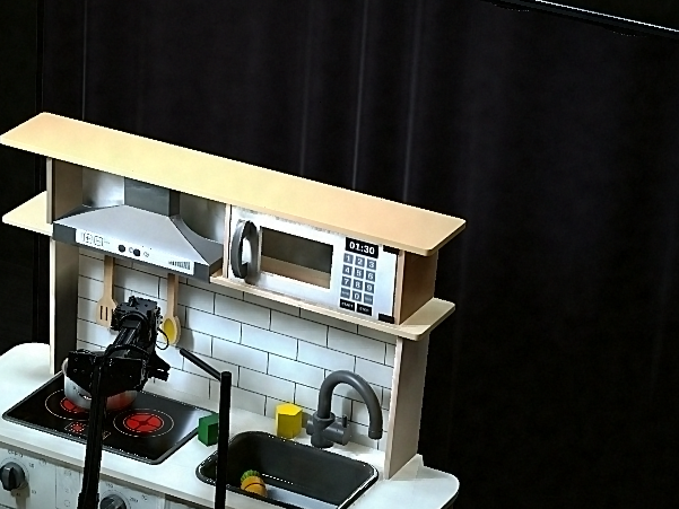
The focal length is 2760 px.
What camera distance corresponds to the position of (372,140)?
485.8cm

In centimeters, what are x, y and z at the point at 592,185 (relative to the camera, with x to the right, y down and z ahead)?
(43.1, -11.7, 469.5)

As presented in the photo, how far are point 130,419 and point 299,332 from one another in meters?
0.30

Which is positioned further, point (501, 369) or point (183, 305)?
point (501, 369)

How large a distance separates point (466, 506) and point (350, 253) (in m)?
1.18

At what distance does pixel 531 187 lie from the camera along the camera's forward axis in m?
4.79

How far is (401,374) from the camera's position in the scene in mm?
4033

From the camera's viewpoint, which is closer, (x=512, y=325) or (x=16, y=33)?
(x=512, y=325)

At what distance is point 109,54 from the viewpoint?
503.5 centimetres

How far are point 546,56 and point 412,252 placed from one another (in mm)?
883

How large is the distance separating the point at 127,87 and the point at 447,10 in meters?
0.69

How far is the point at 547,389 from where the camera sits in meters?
4.93

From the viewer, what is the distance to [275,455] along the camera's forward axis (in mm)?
4191

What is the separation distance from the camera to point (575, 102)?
469.2cm

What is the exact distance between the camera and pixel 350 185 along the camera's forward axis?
4.96 meters

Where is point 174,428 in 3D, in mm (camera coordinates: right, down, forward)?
(-251, 265, 4198)

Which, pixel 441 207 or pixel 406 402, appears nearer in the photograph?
pixel 406 402
